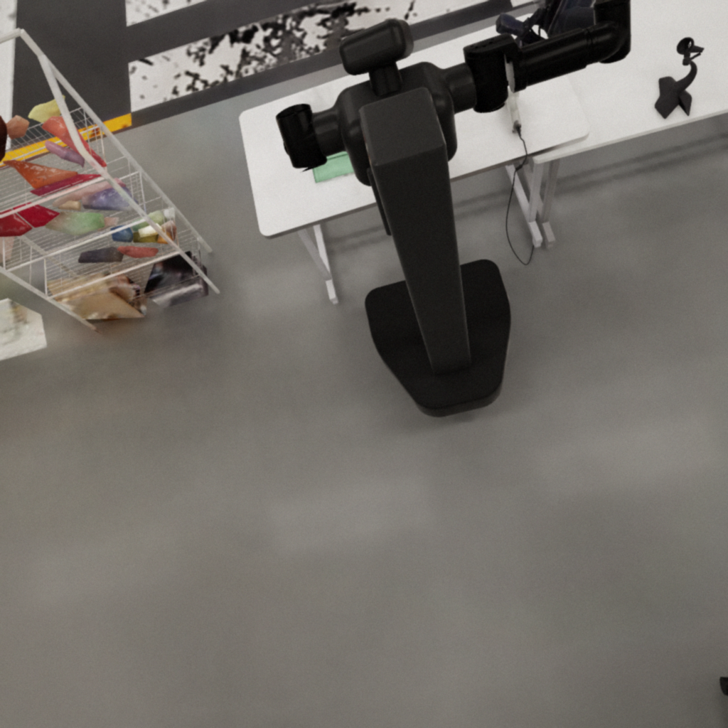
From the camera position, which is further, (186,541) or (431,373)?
(186,541)

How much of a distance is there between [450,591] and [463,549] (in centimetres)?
17.2

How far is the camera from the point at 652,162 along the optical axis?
2.687 meters

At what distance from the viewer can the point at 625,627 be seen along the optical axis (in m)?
2.110

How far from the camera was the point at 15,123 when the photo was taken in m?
2.019

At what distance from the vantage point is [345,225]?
2903 mm

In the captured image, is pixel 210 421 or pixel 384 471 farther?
pixel 210 421

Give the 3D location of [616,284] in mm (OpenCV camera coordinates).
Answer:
(1118, -355, 2533)

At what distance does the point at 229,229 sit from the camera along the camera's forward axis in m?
3.034

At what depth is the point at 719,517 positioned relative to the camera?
7.103 feet

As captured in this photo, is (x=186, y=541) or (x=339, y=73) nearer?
(x=186, y=541)

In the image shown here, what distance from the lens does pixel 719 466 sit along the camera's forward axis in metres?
2.221

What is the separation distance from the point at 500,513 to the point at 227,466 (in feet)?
3.996

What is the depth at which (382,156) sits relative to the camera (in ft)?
3.611

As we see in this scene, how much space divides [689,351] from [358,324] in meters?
1.429

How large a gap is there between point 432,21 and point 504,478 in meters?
2.563

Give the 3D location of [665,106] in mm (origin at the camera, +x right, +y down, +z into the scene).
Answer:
(1025, -876, 1941)
